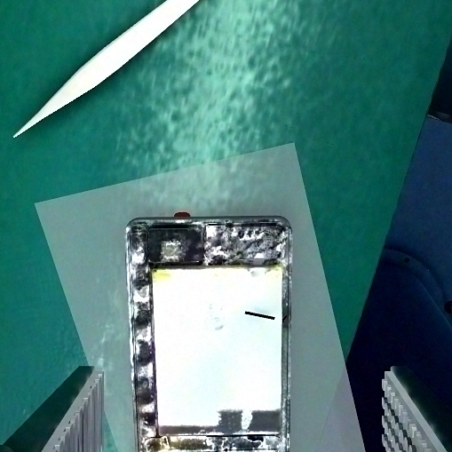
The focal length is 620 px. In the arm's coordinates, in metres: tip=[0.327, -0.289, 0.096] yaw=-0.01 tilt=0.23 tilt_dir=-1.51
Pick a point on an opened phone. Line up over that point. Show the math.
Opened phone: pixel (201, 416)
Where the gripper would land: (237, 259)
Gap right in the picture: about -0.018 m
Gap up in the picture: about -0.079 m
Picture right, in the arm's axes = (cos(yaw), sin(yaw)) = (cos(-0.01), sin(-0.01)) = (1.000, -0.010)
Picture up, in the arm's axes = (-sin(yaw), cos(yaw)) = (0.010, 1.000)
Move = gap right * picture right + gap up * picture up = -0.018 * (1.000, -0.010) + (-0.079) * (0.010, 1.000) = (-0.019, -0.079) m
Target = tip + move = (0.327, -0.289) + (-0.019, -0.079) = (0.308, -0.368) m
Distance to move = sqrt((-0.019)^2 + (-0.079)^2) = 0.081 m
Already lined up (within 0.02 m)? 0.081 >= 0.02, so no
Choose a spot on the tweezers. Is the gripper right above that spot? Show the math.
Tweezers: pixel (158, 23)
Where the gripper would land: (237, 259)
Gap right in the picture: about -0.033 m
Gap up in the picture: about 0.107 m
Picture right, in the arm's axes = (cos(yaw), sin(yaw)) = (cos(-0.01), sin(-0.01)) = (1.000, -0.010)
Picture up, in the arm's axes = (-sin(yaw), cos(yaw)) = (0.010, 1.000)
Move = gap right * picture right + gap up * picture up = -0.033 * (1.000, -0.010) + 0.107 * (0.010, 1.000) = (-0.032, 0.107) m
Target = tip + move = (0.327, -0.289) + (-0.032, 0.107) = (0.295, -0.182) m
Distance to move = sqrt((-0.032)^2 + 0.107^2) = 0.112 m
Lined up (within 0.02 m)? 0.112 >= 0.02, so no
